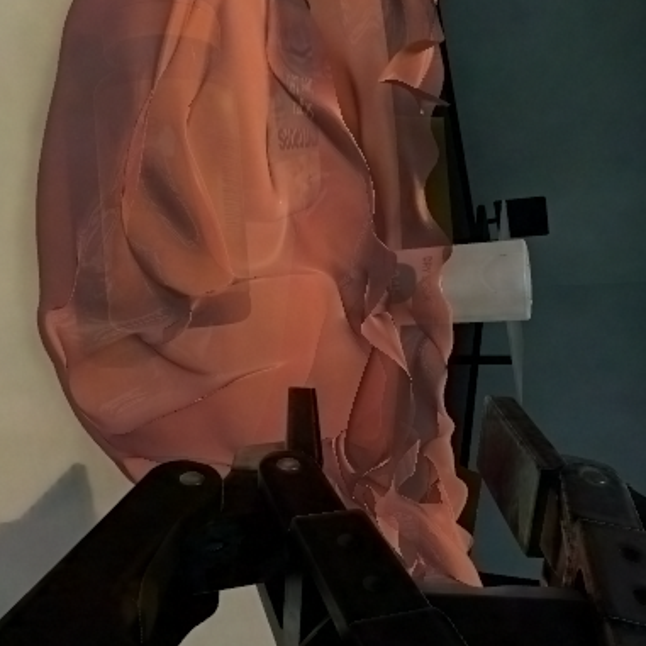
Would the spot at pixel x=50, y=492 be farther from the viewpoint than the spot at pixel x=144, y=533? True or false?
true
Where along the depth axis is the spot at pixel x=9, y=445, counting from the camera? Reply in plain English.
About 18.0 cm.
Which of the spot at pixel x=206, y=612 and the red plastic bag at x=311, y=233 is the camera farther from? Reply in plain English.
My answer is the red plastic bag at x=311, y=233.
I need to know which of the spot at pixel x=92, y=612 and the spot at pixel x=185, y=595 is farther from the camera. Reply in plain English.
Probably the spot at pixel x=185, y=595.
